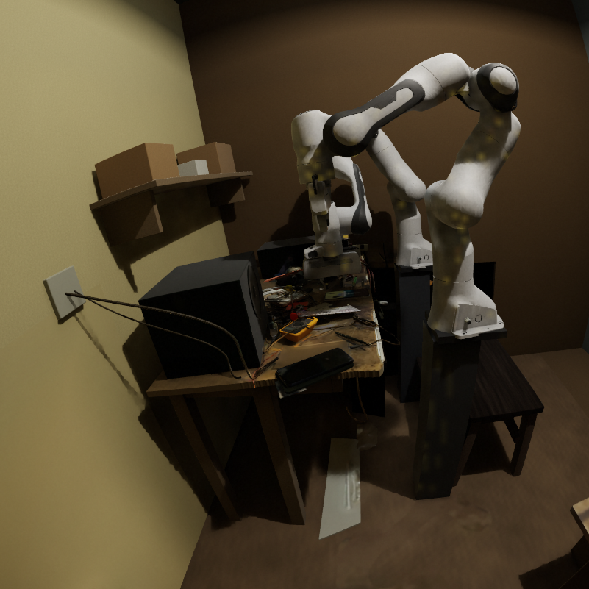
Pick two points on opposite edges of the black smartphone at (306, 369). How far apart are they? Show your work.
Actual size ≈ 17.6 cm
Edges: (281, 379), (347, 354)
Size in the image = √((347 - 281)² + (379 - 354)²) = 71 px
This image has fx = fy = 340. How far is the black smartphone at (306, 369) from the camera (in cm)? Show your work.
Depth = focal length · actual size / size in the image = 340 · 17.6 / 71 = 84.3 cm
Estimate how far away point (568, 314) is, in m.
1.589
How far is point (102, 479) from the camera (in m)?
0.738
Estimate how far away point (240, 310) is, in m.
0.790
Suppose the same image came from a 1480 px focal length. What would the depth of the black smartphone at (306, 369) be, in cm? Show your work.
Depth = focal length · actual size / size in the image = 1480 · 17.6 / 71 = 366.9 cm
